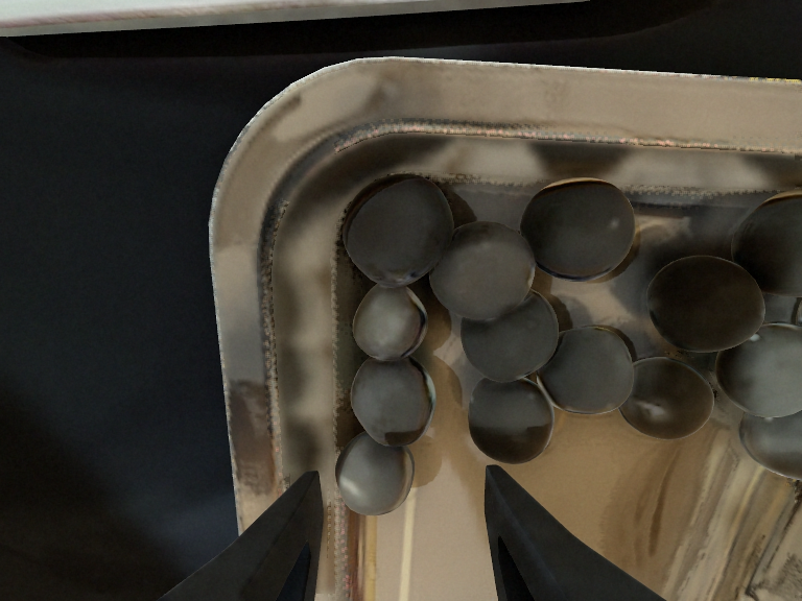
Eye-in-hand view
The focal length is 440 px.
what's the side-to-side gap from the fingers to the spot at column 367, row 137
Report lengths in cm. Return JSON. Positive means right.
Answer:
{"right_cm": -0.7}
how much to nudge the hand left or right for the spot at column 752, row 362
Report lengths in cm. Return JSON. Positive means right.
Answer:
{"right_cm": 10.7}
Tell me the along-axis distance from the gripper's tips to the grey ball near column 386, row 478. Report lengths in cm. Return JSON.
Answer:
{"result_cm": 3.0}
